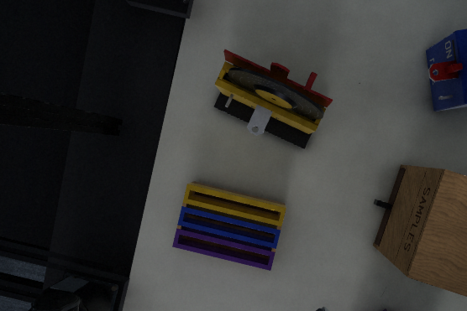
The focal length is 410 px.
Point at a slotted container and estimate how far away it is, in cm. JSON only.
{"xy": [209, 227], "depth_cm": 67.8}
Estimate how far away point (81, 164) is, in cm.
74.0
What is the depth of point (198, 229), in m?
0.678
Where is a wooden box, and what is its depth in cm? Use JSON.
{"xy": [461, 214], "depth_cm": 54.8}
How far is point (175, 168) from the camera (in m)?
0.737
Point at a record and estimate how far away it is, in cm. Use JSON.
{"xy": [276, 88], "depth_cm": 53.9}
